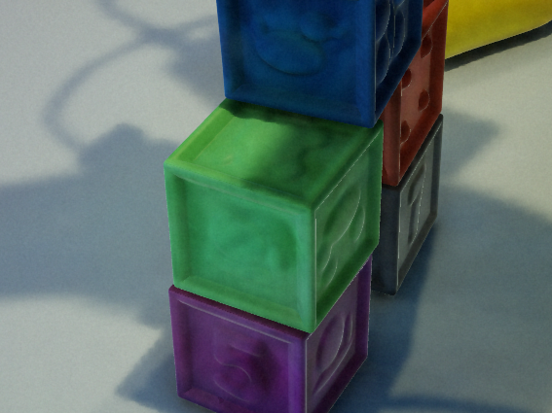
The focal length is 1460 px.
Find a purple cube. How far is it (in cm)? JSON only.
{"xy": [305, 369], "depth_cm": 49.4}
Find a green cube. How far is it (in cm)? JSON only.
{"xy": [288, 261], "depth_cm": 47.3}
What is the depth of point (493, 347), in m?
0.552
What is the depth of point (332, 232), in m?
0.477
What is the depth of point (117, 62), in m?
0.720
